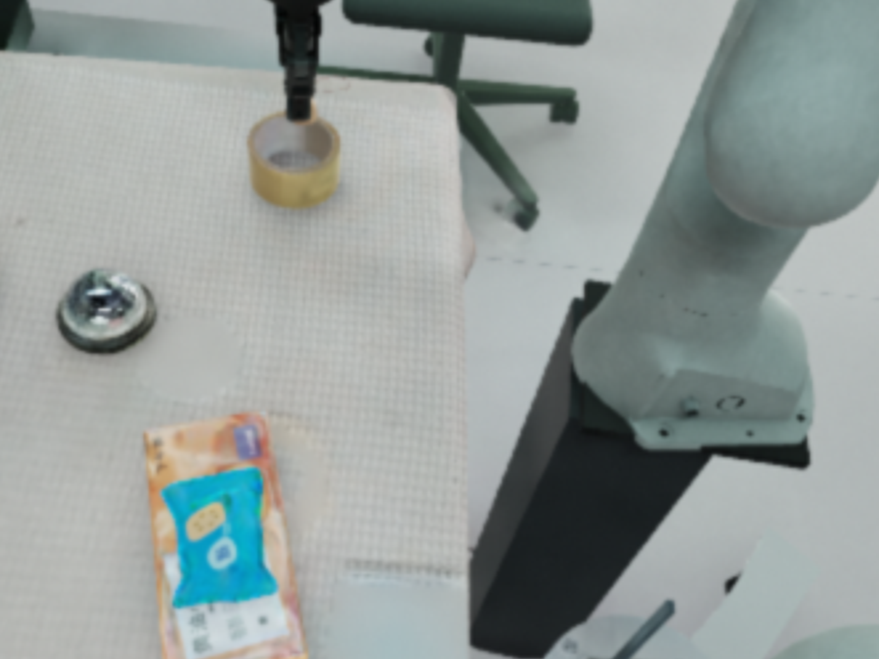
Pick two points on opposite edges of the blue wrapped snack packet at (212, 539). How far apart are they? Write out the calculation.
Actual size ≈ 6.1 cm
Endpoints: (178, 544), (262, 532)
Size in pixels = √((262 − 178)² + (544 − 532)²) = 85 px
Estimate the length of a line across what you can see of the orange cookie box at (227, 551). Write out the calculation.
Actual size ≈ 9.8 cm
Endpoints: (154, 563), (289, 541)
Size in pixels = √((289 − 154)² + (563 − 541)²) = 137 px
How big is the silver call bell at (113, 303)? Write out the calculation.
Actual size ≈ 7.7 cm
Endpoints: (73, 345), (136, 281)
Size in pixels = √((136 − 73)² + (345 − 281)²) = 90 px
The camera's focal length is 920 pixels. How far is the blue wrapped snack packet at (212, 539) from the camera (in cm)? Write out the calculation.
Distance = focal length × actual size ÷ size in pixels = 920 × 6.1 ÷ 85 = 66.0 cm
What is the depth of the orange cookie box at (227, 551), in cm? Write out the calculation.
Distance = focal length × actual size ÷ size in pixels = 920 × 9.8 ÷ 137 = 65.8 cm
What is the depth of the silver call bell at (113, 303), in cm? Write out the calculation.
Distance = focal length × actual size ÷ size in pixels = 920 × 7.7 ÷ 90 = 78.7 cm
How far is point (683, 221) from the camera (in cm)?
65.7
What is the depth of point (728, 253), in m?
0.650
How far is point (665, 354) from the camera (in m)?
0.743
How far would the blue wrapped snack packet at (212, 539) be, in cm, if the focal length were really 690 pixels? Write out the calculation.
Distance = focal length × actual size ÷ size in pixels = 690 × 6.1 ÷ 85 = 49.5 cm
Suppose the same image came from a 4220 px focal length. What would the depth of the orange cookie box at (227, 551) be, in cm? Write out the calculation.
Distance = focal length × actual size ÷ size in pixels = 4220 × 9.8 ÷ 137 = 301.9 cm
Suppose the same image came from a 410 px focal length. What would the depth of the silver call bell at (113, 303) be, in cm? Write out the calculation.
Distance = focal length × actual size ÷ size in pixels = 410 × 7.7 ÷ 90 = 35.1 cm
